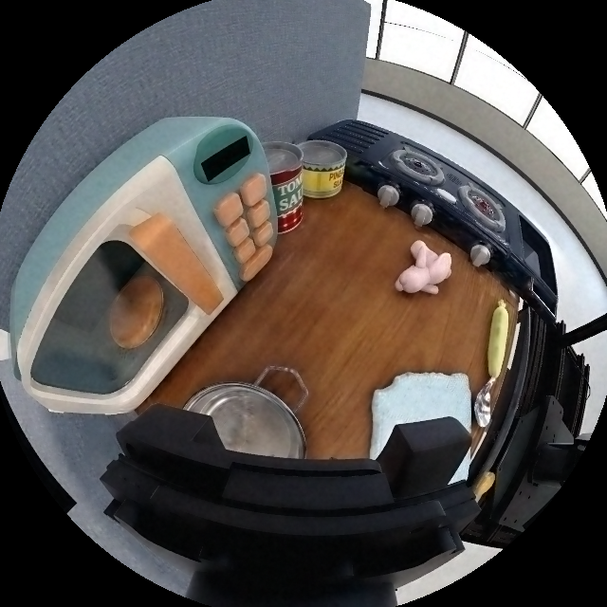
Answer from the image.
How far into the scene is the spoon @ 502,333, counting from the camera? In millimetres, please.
169

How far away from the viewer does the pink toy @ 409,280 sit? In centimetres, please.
19.1

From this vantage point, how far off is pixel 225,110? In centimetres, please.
16.1

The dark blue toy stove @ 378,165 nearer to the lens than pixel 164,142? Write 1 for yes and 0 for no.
0

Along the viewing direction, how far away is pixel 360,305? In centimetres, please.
20.2

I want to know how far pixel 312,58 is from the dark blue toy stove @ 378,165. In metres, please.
0.202

